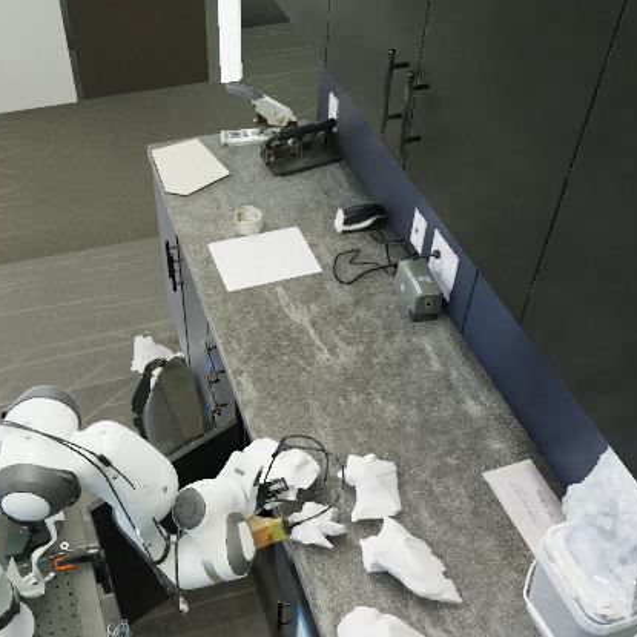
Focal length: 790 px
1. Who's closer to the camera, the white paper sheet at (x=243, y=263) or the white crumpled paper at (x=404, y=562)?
The closer one is the white crumpled paper.
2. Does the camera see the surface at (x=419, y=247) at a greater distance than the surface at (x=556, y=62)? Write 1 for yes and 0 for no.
1
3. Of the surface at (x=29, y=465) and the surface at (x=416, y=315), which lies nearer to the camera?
The surface at (x=29, y=465) is in front.
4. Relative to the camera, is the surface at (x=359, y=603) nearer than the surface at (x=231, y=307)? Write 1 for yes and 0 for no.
1
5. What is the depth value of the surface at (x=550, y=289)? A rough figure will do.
About 1.1m.
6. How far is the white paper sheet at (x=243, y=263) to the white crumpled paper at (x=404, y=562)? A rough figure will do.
Around 1.1m, point to point.
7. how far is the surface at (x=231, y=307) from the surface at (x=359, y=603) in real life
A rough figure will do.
About 0.9m.
